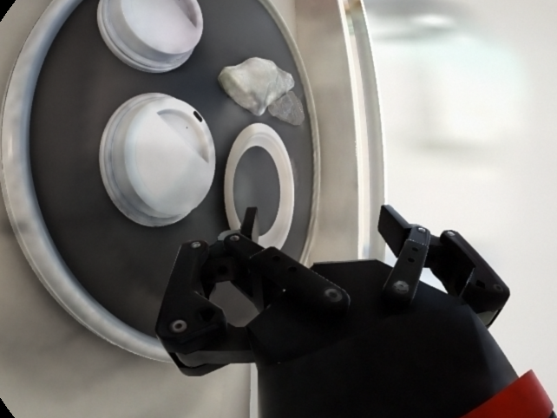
Q: What's the spatial distance between the point at (x=313, y=266) and the crumpled tissue at (x=257, y=92)?
A: 20.0 cm
Q: What's the depth to the point at (x=320, y=72)?
A: 42.2 cm
Q: Need the closer of the point at (x=313, y=266) and the crumpled tissue at (x=257, y=92) to the camera.
A: the point at (x=313, y=266)
Q: Can you measure the white cup lid at (x=131, y=5) to the point at (x=81, y=110)?
A: 7.1 cm
Q: Estimate depth: the point at (x=267, y=204).
A: 28.2 cm
Q: Less than 6 cm from the camera: is that where the white cup lid at (x=131, y=5) is? Yes or no?
A: no
Q: Are the camera and the point at (x=248, y=192) separated by more than 20 cm? Yes or no?
A: yes
Q: So how far away from us is the point at (x=210, y=145) in this picture?
A: 16.5 cm
